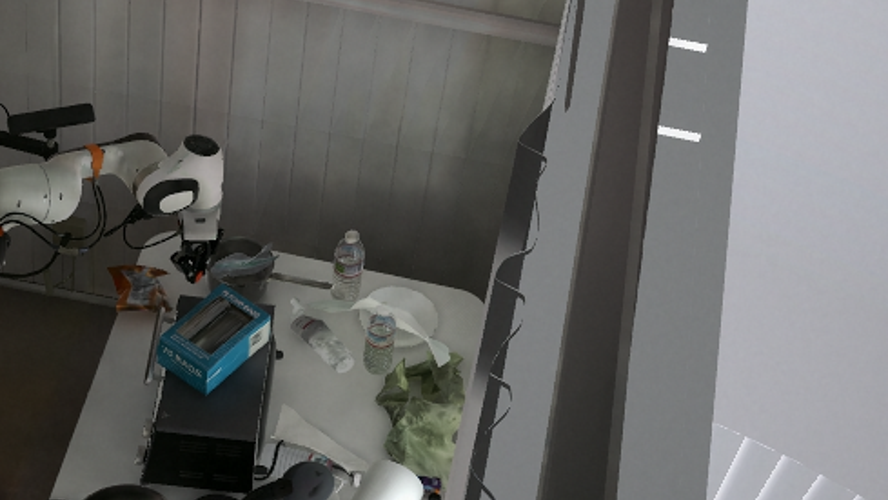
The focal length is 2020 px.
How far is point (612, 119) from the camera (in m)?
2.47
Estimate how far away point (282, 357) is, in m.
4.28
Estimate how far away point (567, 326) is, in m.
2.23
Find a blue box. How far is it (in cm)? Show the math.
Pixel: (220, 333)
Opposite edges: (174, 373), (253, 303)
Size in pixels = sqrt((253 - 174)^2 + (373 - 303)^2) = 106 px
Actual size: about 21.3 cm
Depth = focal length * actual size / size in pixels = 2020 * 21.3 / 106 = 405.9 cm
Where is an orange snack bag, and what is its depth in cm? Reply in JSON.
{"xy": [137, 293], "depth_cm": 438.3}
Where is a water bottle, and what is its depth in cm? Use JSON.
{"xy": [347, 290], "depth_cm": 443.6}
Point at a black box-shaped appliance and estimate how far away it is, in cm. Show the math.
Pixel: (182, 428)
Opposite edges: (158, 389), (270, 401)
Size in pixels = sqrt((270 - 158)^2 + (401 - 389)^2) = 113 px
Actual size: about 22.9 cm
Depth = focal length * actual size / size in pixels = 2020 * 22.9 / 113 = 409.4 cm
